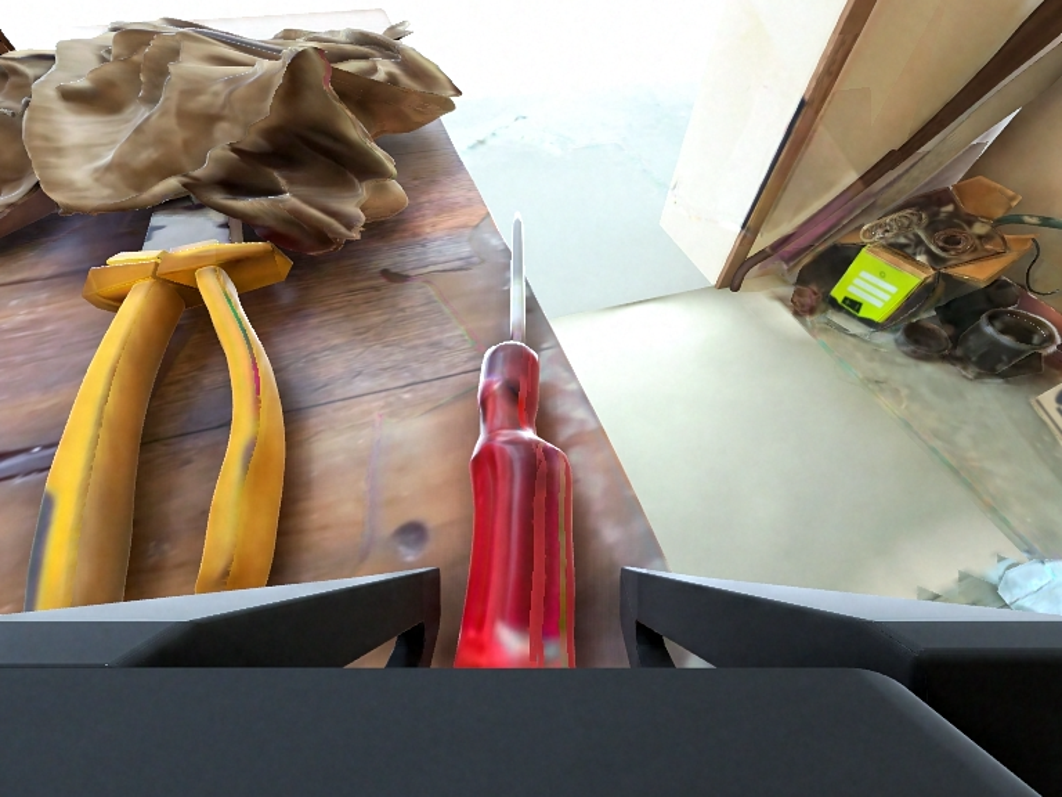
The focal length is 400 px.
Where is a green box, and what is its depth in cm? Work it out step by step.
Position in the image: (885, 281)
Endpoints: (845, 273), (895, 309)
Apparent size = √((895 − 845)² + (309 − 273)²) = 62 px
Real size ≈ 17.7 cm
Depth = focal length × real size ÷ apparent size = 400 × 17.7 ÷ 62 = 114.2 cm
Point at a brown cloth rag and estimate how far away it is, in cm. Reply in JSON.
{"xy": [174, 130], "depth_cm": 17.4}
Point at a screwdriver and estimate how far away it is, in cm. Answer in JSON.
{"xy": [512, 515], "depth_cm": 9.5}
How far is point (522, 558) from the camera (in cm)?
8.9
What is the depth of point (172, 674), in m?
0.03
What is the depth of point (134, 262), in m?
0.15
